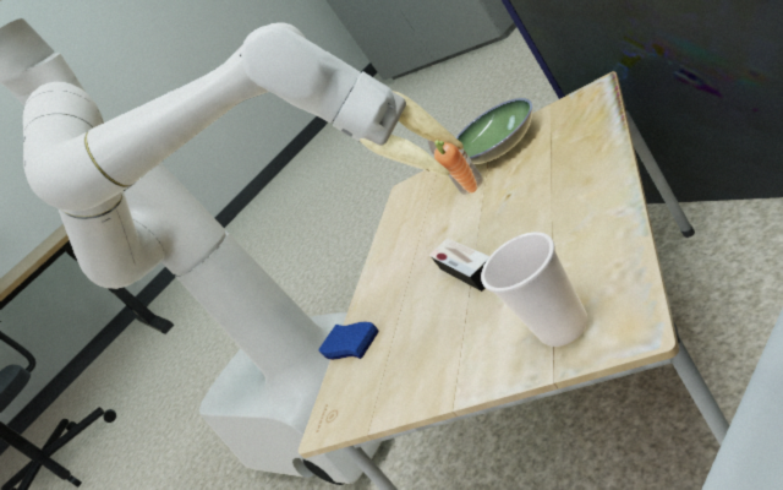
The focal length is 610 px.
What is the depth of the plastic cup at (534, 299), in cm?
80.1
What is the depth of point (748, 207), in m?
1.43
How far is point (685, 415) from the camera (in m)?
1.14
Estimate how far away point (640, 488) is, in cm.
108.7
